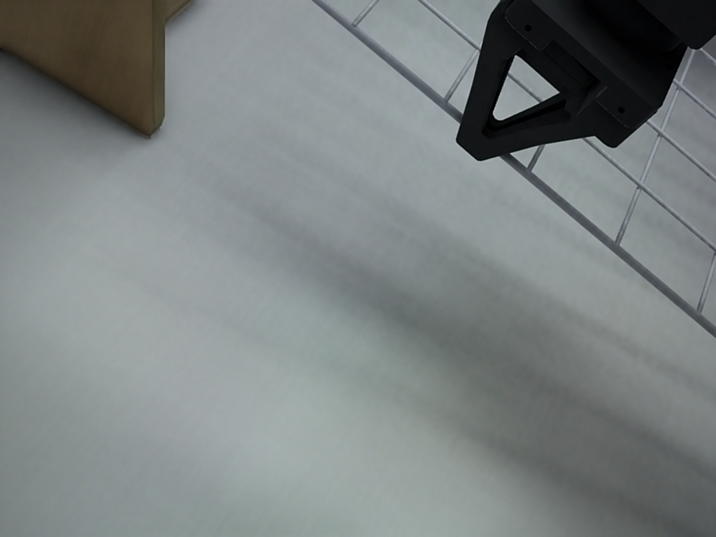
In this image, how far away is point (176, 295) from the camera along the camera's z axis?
0.56 metres

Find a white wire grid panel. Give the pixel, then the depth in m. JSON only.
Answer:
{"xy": [604, 239], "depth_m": 0.559}

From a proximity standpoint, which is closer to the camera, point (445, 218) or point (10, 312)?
point (10, 312)

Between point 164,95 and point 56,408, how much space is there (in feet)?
0.58

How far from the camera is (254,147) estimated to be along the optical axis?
63.8 cm

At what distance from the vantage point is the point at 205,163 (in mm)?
617

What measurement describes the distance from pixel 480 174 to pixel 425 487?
0.21 metres

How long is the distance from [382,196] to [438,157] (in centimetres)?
5.4

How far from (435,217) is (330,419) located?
15.1cm

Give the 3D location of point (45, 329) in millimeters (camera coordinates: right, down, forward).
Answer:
(-127, 25, 520)

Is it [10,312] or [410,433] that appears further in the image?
[410,433]

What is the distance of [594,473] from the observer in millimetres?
580

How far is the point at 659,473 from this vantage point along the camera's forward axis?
59.5 cm

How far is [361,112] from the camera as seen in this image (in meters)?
0.69

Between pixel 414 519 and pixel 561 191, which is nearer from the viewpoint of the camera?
pixel 414 519

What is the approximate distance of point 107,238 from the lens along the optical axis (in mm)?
564

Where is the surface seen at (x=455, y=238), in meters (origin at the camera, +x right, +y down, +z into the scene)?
(0.050, -0.015, 0.649)

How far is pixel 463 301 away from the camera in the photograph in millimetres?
621
